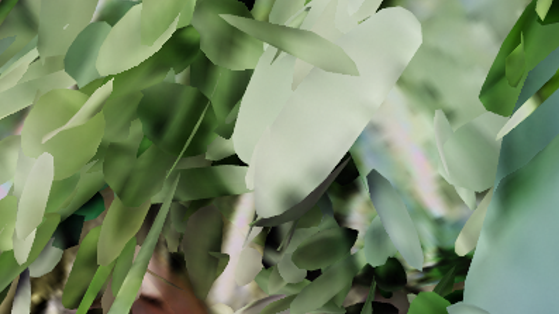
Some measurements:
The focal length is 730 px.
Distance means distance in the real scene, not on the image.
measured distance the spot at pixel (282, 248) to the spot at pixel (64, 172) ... 5.4 centimeters.
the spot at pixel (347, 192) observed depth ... 19.9 centimeters.
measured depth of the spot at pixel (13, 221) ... 14.8 centimeters.
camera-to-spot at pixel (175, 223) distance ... 22.2 centimeters.
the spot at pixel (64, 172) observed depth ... 14.7 centimeters.
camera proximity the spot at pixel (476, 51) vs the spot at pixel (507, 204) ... The spot at pixel (507, 204).
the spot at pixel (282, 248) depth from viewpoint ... 17.3 centimeters.
